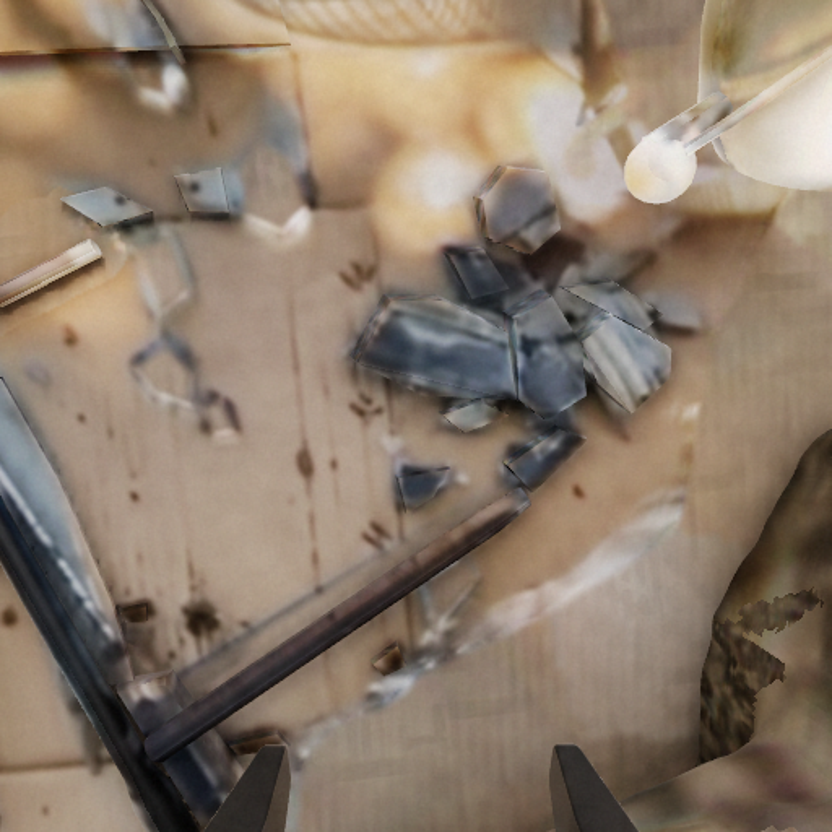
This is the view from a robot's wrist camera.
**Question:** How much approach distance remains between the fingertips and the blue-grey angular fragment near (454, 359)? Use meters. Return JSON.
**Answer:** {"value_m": 0.230}

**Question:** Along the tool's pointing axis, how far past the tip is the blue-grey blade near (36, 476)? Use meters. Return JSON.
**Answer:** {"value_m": 0.205}

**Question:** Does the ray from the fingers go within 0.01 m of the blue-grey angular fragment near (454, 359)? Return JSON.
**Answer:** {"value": false}

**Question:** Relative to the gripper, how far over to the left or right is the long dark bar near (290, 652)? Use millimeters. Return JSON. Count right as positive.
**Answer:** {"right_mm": -65}

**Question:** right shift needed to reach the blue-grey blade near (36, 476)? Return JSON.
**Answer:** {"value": false}

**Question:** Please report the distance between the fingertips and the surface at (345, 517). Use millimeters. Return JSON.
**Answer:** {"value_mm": 232}

